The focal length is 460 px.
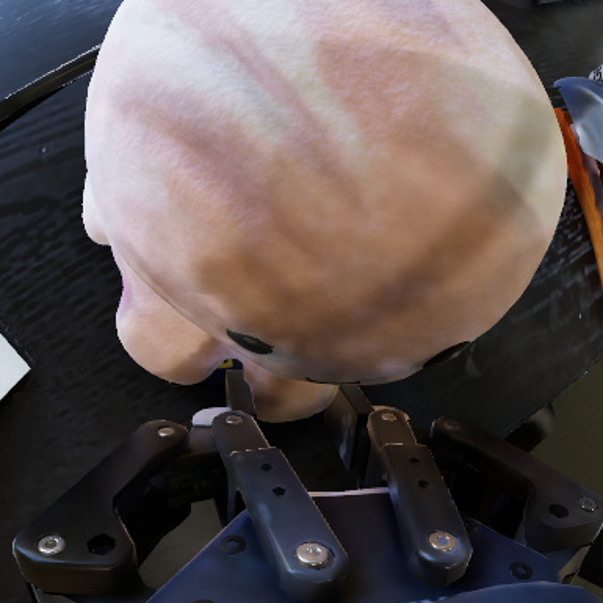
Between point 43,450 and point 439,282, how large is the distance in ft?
0.54

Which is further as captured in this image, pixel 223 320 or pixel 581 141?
pixel 581 141

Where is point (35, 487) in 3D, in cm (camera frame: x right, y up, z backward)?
(-10.8, -7.4, -15.6)

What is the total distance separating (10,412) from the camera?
0.521ft

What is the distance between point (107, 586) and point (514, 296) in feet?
0.32

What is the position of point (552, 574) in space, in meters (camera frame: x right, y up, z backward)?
(0.053, -0.051, -0.072)

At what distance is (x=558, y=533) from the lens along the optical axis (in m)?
0.08

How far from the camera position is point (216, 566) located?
7.1cm

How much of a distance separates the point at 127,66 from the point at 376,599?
0.10 m

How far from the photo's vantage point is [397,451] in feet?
0.34

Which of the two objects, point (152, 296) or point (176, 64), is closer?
point (176, 64)

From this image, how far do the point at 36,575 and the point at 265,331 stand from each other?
0.06 metres

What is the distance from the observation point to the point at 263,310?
0.08 meters

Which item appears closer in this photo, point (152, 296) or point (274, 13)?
point (274, 13)

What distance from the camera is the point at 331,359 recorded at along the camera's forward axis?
9.2 centimetres

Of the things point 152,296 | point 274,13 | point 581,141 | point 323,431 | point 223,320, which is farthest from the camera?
point 581,141

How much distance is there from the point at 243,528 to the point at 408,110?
0.261 ft

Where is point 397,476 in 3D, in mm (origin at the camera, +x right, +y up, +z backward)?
(22, -37, -94)

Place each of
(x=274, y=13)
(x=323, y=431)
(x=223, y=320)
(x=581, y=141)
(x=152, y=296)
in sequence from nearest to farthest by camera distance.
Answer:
(x=274, y=13), (x=223, y=320), (x=152, y=296), (x=323, y=431), (x=581, y=141)

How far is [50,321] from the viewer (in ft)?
0.55

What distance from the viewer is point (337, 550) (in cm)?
7.0

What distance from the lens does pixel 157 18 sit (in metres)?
0.07

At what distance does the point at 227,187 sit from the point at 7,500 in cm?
16.9
